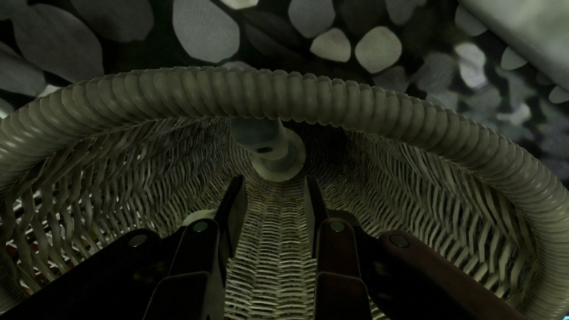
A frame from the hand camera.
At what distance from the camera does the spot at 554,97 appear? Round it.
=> about 11 in
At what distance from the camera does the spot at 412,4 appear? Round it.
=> about 10 in
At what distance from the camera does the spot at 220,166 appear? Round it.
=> about 13 in
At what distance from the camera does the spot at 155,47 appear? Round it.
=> about 10 in
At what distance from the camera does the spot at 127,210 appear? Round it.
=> about 6 in
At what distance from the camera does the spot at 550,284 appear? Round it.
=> about 3 in
